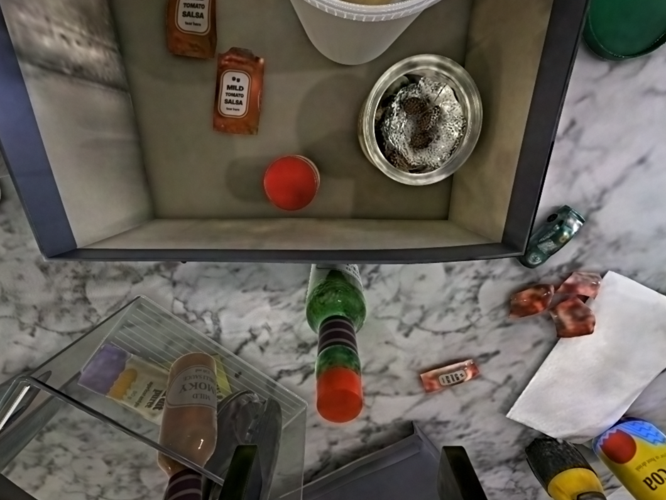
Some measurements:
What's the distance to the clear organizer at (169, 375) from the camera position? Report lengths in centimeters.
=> about 26.1 centimeters
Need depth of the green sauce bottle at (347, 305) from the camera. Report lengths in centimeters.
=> about 19.9 centimeters
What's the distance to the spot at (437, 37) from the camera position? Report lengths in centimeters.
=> about 23.1 centimeters
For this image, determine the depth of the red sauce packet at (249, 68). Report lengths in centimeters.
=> about 23.5 centimeters
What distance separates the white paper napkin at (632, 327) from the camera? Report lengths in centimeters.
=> about 33.1 centimeters
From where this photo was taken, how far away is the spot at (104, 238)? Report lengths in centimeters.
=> about 21.8 centimeters
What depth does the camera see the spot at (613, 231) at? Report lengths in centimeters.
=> about 29.6 centimeters
